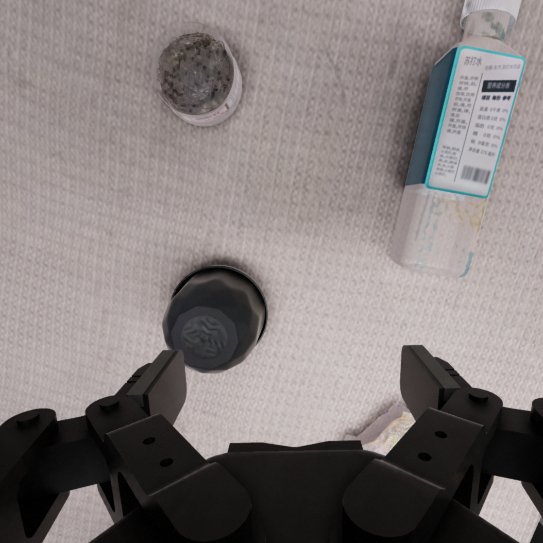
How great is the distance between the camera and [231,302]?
0.862 ft

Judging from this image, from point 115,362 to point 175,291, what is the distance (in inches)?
3.84

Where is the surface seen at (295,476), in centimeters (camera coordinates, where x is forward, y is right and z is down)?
(7.5, 0.5, 4.2)

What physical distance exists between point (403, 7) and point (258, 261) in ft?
0.723

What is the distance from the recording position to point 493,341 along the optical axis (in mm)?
326

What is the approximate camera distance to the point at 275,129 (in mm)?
305

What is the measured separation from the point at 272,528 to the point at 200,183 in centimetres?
28.3

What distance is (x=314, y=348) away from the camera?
0.335 meters

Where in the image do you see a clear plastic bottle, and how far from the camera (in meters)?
[449, 235], 0.262 meters

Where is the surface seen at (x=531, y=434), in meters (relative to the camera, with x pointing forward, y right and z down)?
(0.090, 0.066, 0.041)

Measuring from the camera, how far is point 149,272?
33.0 cm

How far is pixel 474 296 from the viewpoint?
0.320 metres

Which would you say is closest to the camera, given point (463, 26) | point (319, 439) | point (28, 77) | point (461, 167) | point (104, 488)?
point (104, 488)

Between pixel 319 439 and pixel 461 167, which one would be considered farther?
pixel 319 439

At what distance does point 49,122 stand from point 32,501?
11.82 inches

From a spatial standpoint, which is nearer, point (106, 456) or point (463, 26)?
point (106, 456)

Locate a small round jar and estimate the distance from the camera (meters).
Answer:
(180, 69), 0.268 meters

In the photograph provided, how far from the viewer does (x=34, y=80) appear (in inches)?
12.10

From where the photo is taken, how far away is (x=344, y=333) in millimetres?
331
